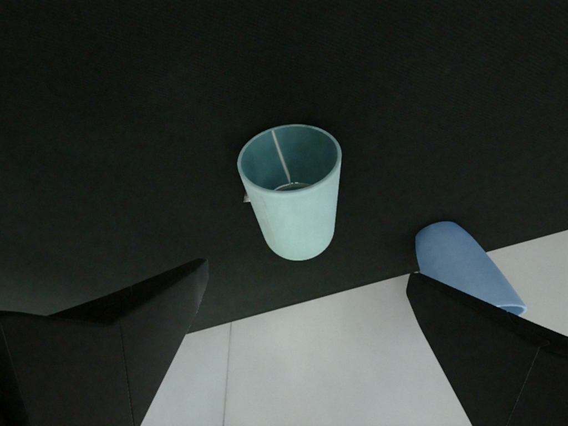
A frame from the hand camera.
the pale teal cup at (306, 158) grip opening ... 65 mm.
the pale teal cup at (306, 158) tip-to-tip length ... 108 mm.
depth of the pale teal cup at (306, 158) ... 217 mm.
